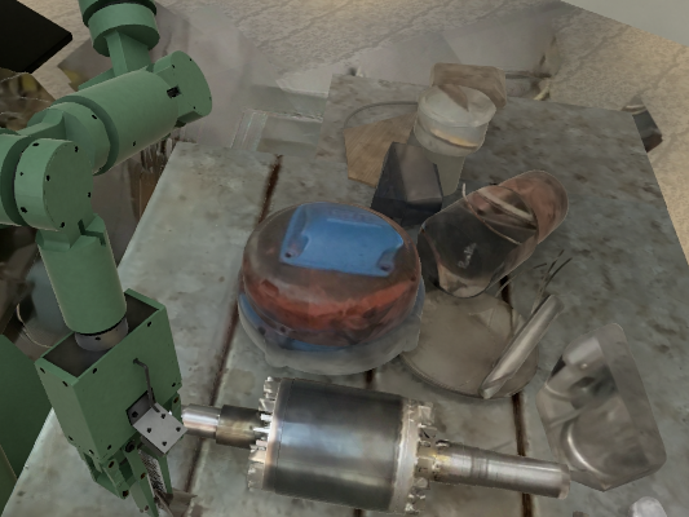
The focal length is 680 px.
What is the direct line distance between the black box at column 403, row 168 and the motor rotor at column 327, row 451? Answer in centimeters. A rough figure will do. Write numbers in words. fifty-six centimetres
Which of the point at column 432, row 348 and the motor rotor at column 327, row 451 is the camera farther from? the point at column 432, row 348
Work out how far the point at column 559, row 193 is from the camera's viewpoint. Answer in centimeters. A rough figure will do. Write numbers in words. one hundred five centimetres
